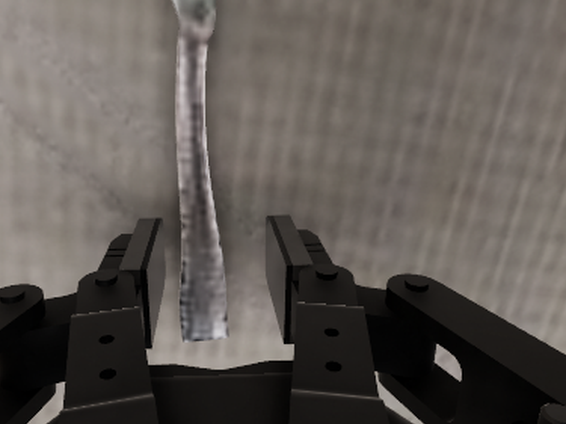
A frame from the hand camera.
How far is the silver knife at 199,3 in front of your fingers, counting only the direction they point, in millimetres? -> 29 mm from the fingertips.
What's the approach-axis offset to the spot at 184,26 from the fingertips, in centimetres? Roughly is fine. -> Around 3 cm forward.
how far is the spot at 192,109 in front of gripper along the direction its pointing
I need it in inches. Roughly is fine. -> Approximately 1 in.
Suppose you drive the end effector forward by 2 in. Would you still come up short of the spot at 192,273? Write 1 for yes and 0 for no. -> 0
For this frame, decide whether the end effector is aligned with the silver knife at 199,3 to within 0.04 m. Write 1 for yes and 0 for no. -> 0
